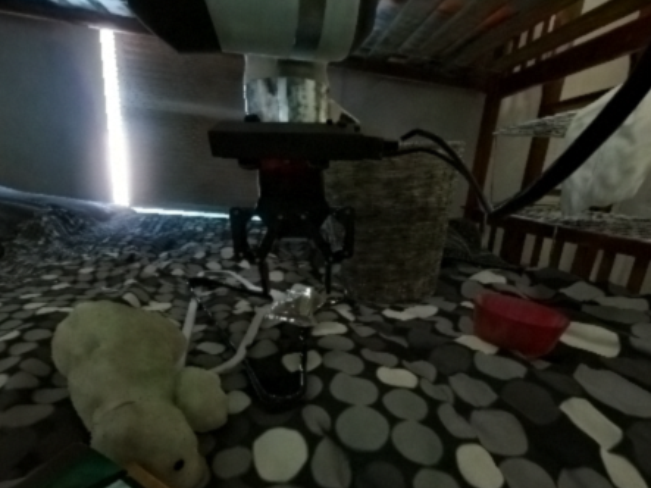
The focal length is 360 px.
Looking at the clear plastic packet @ 290,309 and the white teddy bear @ 160,412, the one further back is the clear plastic packet.
The camera sees the white wire shelf rack @ 642,228 at a depth of 63.5 cm.
The photo places the red bowl @ 507,324 at a depth of 40.1 cm.
